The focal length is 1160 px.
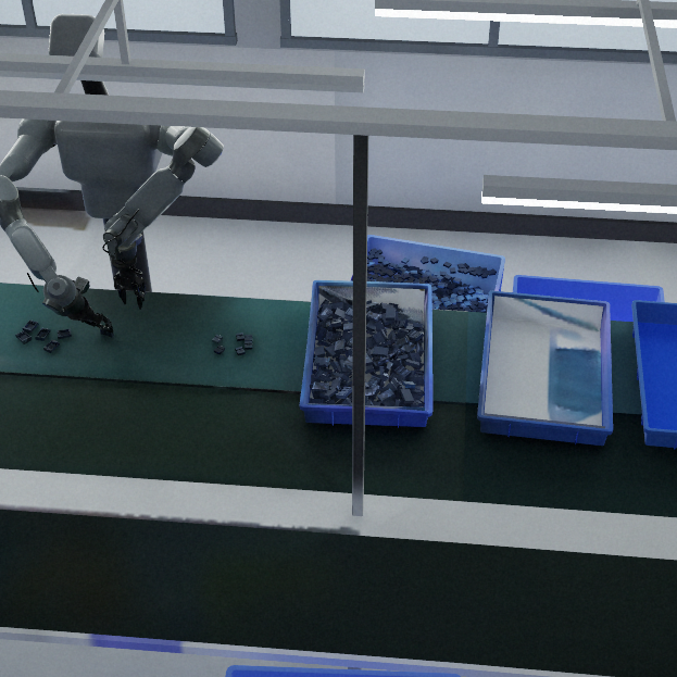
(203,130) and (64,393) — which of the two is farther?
(64,393)

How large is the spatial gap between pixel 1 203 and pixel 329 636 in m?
1.588

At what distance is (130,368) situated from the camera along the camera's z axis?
3631mm

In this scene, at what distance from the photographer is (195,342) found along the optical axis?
3.719 meters

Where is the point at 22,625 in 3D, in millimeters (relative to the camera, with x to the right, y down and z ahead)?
(-799, 724, 2940)

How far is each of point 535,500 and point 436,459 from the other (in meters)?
0.306

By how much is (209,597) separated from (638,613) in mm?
1092

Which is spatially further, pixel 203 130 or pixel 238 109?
pixel 203 130

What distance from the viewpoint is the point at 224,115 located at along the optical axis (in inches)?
92.79

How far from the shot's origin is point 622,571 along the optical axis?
3.057 m

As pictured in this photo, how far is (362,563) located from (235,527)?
364mm

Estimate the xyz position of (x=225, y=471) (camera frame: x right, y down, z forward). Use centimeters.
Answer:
(-32.4, 38.0, 333.2)

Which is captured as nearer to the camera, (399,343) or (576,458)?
(576,458)

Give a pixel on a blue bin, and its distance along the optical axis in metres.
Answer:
(526, 338), 3.721 metres

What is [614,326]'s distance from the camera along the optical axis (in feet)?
12.357

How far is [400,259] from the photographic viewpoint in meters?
4.422

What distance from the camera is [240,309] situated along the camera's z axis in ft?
12.598

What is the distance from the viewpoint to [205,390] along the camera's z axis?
3574 mm
